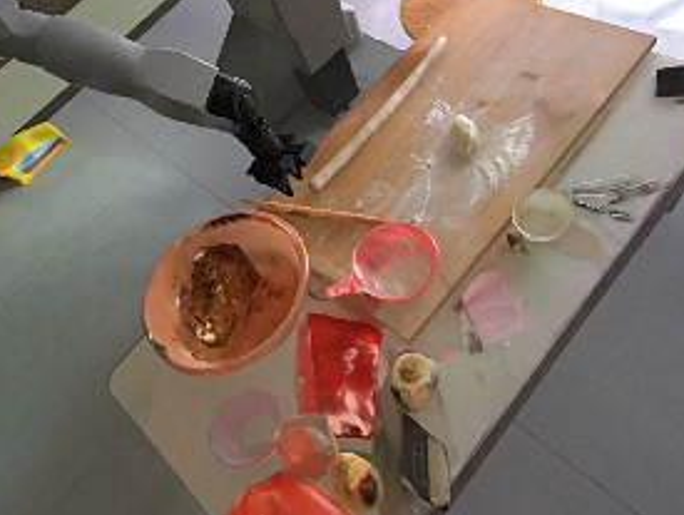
Q: distance camera the small white container near (538, 205)
[cm]
A: 101.5
Q: Tell me how far into the scene the wooden rolling pin near (317, 215) sits, measured from the camera. [cm]
A: 112.7
Q: Checking: how far is the pink paper sheet near (478, 302) from my camera right now? [cm]
A: 96.2
Q: dist the wooden rolling pin near (317, 215) to the floured wooden board near (503, 83)? [cm]
A: 51.8
